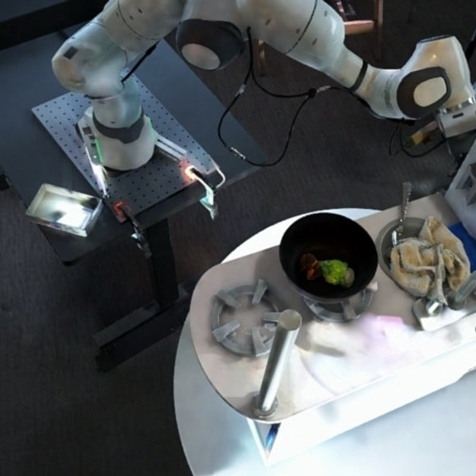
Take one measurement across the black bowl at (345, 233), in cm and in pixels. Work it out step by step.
Physical span ~ 16.8 cm
Edges: (292, 222), (361, 290)
Apparent span = sqrt((361 - 292)**2 + (290 - 222)**2) = 97 px
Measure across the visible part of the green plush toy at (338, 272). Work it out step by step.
Physical span ~ 6.1 cm
Edges: (321, 268), (354, 276)
Apparent span = sqrt((354 - 321)**2 + (276 - 268)**2) = 34 px
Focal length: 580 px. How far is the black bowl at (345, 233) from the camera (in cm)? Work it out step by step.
Distance from the camera = focal length * physical span / apparent span = 580 * 16.8 / 97 = 100.5 cm
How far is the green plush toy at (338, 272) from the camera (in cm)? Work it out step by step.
Distance from the camera = focal length * physical span / apparent span = 580 * 6.1 / 34 = 104.1 cm
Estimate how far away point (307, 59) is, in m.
1.013
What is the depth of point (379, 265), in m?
1.088
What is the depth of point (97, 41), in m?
1.159
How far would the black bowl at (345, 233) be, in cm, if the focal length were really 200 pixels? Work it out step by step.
Distance from the camera = focal length * physical span / apparent span = 200 * 16.8 / 97 = 34.6 cm
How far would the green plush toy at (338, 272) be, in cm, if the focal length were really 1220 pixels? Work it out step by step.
Distance from the camera = focal length * physical span / apparent span = 1220 * 6.1 / 34 = 218.9 cm
